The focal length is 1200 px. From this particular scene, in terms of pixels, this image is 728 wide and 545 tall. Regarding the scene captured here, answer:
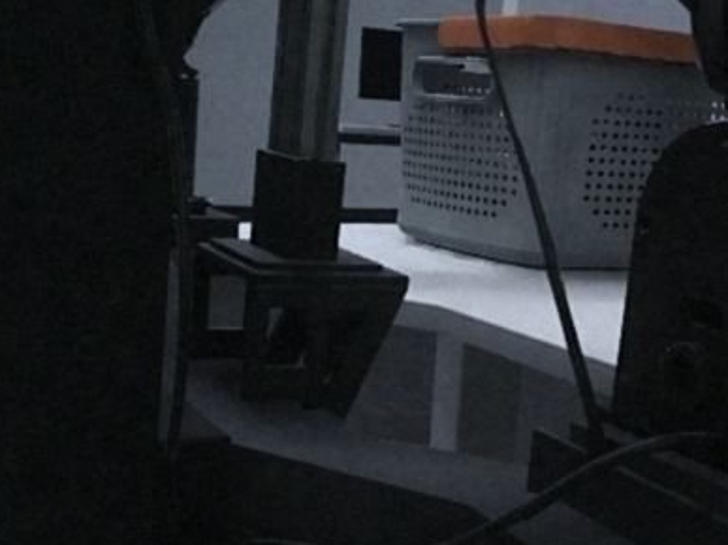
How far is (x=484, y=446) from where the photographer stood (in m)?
1.221

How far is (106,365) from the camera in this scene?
422 mm

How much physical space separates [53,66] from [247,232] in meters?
0.715

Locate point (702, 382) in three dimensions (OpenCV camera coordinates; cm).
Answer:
(8.3, 2.7, 28.7)

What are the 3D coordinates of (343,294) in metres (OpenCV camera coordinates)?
(-0.009, 0.010, 0.533)

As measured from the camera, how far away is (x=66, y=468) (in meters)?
0.423

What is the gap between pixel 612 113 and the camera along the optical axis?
0.949 metres

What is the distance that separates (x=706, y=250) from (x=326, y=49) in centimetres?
27.8

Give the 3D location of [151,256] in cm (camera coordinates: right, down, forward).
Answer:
(-7.3, -0.5, 42.2)

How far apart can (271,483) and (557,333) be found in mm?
303

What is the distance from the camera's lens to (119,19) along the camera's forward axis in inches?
15.87

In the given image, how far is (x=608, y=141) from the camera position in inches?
37.49

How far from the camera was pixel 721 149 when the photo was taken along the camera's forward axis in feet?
0.943

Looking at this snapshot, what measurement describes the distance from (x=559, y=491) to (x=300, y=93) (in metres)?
0.291

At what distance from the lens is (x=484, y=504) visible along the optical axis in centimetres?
32.0

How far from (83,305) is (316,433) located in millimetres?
128

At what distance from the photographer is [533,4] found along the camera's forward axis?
4.411ft
